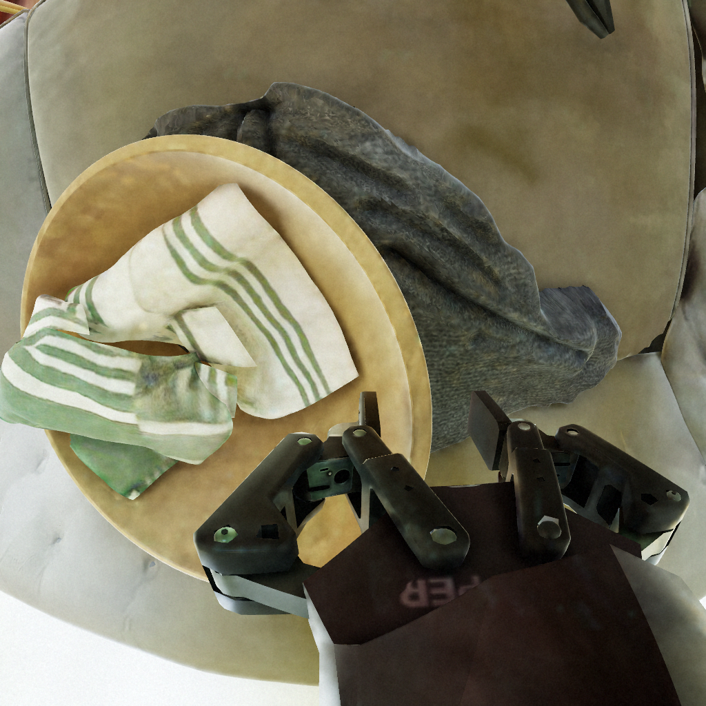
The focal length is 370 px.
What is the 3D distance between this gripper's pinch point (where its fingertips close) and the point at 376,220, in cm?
12.1

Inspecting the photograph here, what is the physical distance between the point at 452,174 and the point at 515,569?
31.1 cm

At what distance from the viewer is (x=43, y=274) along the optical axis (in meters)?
0.18

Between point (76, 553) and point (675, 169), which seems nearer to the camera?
point (675, 169)

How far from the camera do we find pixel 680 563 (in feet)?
0.77

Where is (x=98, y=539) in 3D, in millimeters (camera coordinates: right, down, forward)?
(-296, 217, 315)

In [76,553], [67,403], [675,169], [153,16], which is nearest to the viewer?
[67,403]

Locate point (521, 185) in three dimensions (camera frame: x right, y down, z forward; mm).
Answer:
(156, -154, 290)

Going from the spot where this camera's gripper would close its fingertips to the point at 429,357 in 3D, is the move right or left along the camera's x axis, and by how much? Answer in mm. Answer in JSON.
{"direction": "right", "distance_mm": 25}

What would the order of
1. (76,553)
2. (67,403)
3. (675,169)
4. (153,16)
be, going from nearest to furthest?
1. (67,403)
2. (153,16)
3. (675,169)
4. (76,553)

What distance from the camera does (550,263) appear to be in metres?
0.32

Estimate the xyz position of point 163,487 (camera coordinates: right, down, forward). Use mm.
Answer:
(-156, 111, 261)

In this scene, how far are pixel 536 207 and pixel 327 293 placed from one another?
223 millimetres

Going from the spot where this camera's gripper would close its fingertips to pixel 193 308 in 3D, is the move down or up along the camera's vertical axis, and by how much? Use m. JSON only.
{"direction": "up", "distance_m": 0.056}

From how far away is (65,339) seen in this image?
0.15 meters

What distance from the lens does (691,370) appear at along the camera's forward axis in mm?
326

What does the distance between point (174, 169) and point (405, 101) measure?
20.9 cm

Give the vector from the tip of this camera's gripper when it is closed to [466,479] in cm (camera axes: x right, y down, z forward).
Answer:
(8.2, 10.2, 17.4)

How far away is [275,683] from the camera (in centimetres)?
31.8

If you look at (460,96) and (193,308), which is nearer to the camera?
(193,308)

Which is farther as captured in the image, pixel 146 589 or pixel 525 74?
pixel 146 589

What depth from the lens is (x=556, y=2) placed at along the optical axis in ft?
0.61

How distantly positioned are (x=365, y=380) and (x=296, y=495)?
126mm

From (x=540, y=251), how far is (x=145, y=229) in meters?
0.34

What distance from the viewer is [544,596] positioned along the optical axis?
0.111 feet

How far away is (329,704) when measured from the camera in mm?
41

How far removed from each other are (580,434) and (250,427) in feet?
0.84
